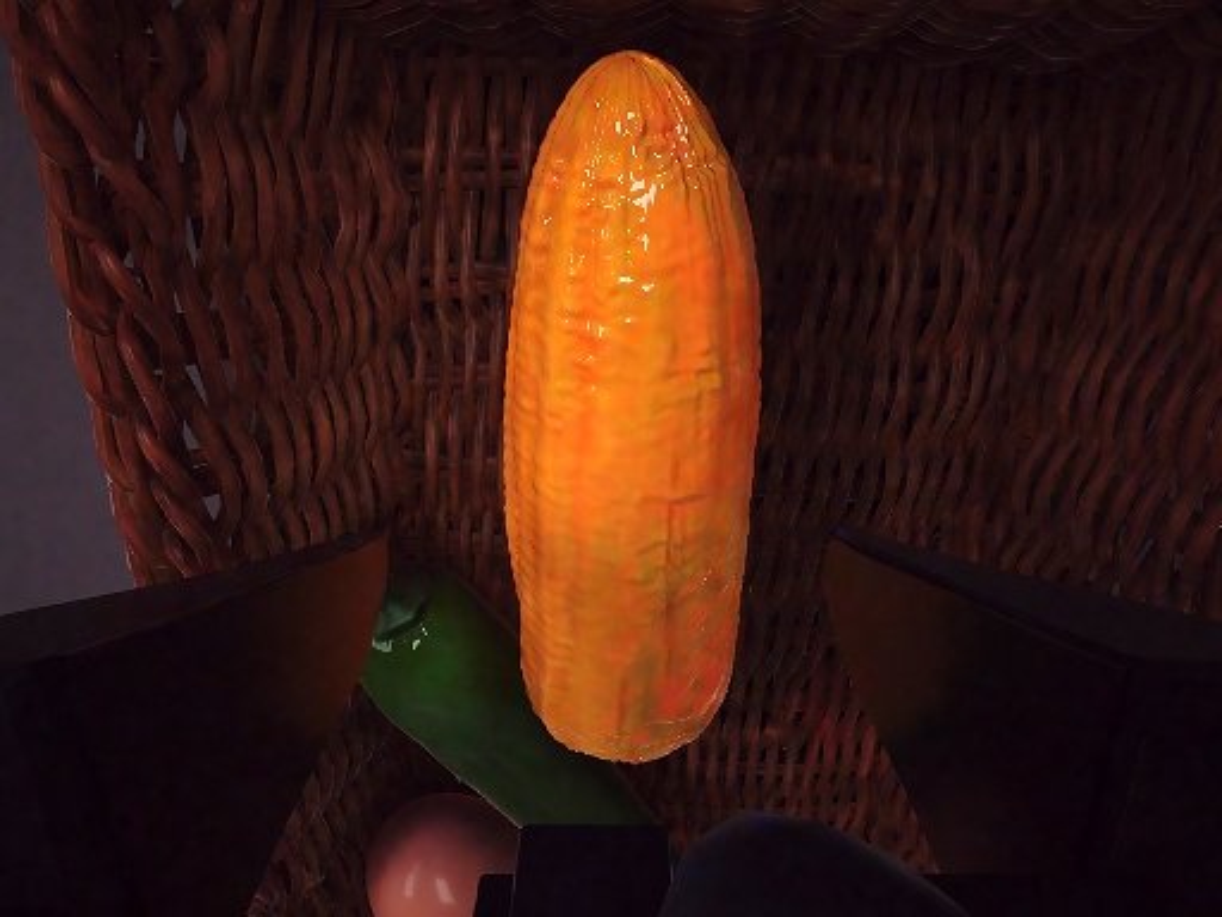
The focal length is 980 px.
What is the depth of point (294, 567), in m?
0.117
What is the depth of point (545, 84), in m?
0.174
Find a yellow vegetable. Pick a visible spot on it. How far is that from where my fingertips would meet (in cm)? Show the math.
Where the fingertips would meet: pixel (598, 545), depth ~ 14.9 cm
Yellow vegetable: pixel (681, 306), depth ~ 14.8 cm
Ahead = object depth - fingertip depth = 14.8 - 14.9 = -0.1 cm
Right of the fingertips ~ 1.3 cm
Down from the fingertips ~ -3.6 cm
Straight-line distance = sqrt(ahead**2 + right**2 + down**2) = sqrt((-0.1)**2 + 1.3**2 + (-3.6)**2) = 3.8 cm
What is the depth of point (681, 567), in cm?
17.0
